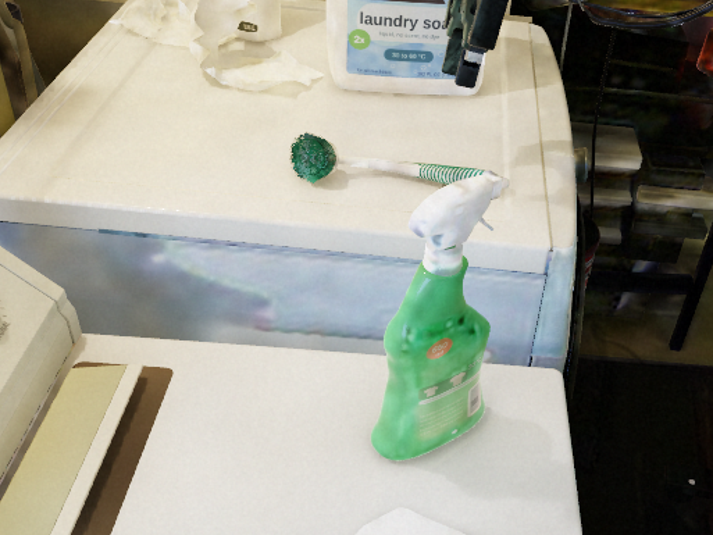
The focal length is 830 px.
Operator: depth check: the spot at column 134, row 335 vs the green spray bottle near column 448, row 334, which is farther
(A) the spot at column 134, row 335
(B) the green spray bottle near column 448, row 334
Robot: A
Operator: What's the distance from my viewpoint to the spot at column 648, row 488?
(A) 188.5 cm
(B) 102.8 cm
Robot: A
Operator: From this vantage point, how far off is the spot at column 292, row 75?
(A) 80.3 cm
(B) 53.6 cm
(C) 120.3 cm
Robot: C
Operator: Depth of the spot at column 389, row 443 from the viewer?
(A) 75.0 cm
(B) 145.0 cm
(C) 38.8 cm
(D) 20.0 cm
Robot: A
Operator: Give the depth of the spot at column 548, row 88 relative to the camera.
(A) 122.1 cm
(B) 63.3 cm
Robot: A
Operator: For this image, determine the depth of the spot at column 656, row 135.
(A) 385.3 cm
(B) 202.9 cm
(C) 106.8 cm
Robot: B
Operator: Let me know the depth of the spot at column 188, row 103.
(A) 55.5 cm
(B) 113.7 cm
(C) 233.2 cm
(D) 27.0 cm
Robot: B
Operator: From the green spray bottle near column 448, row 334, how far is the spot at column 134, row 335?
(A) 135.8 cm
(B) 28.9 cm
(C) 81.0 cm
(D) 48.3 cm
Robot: D
